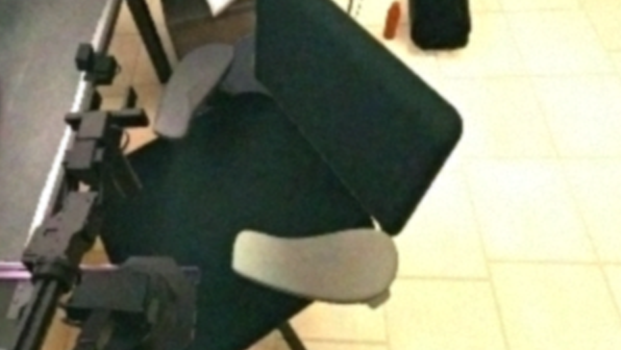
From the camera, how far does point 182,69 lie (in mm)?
1000

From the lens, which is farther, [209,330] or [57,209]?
[209,330]

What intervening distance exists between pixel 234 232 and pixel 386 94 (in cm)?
44.5

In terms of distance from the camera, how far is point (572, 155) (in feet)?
5.56

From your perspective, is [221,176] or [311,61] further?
[221,176]

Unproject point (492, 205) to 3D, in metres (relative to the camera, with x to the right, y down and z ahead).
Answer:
(0.562, 0.077, 1.611)

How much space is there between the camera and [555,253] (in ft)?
5.09

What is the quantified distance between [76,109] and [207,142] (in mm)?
313

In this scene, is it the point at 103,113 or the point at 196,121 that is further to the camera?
the point at 196,121

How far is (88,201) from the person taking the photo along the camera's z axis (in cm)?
46.4

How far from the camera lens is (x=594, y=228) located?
5.209 feet

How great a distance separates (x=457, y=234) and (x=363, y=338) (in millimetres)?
435

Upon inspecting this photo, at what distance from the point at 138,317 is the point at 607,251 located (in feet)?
4.79

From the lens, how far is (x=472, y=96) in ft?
5.89

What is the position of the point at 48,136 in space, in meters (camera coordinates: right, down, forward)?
(-0.504, -0.073, 0.818)

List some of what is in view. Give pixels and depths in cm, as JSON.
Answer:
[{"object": "chair", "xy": [224, 176], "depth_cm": 103.0}]

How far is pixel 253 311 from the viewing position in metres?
0.91

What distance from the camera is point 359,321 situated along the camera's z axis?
1446mm
